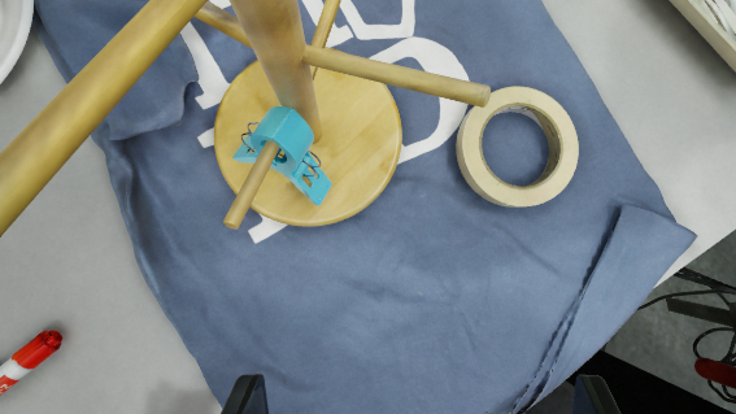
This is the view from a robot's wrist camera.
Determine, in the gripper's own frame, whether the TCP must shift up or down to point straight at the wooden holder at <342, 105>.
up
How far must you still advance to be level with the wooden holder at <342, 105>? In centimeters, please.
30.1
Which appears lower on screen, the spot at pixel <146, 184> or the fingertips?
the fingertips
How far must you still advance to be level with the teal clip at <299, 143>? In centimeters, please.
16.3
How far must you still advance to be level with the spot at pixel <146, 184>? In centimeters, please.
25.5
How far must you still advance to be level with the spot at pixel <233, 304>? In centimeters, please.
22.4
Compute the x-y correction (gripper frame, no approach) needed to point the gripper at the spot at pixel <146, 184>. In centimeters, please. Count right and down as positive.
-23.0, 4.1
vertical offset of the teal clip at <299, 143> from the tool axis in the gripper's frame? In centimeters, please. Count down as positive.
-2.4
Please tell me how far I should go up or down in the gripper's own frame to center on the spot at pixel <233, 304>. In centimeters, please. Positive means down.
13.8
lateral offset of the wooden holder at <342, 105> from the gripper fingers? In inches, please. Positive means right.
-2.7
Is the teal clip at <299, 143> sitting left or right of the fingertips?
left
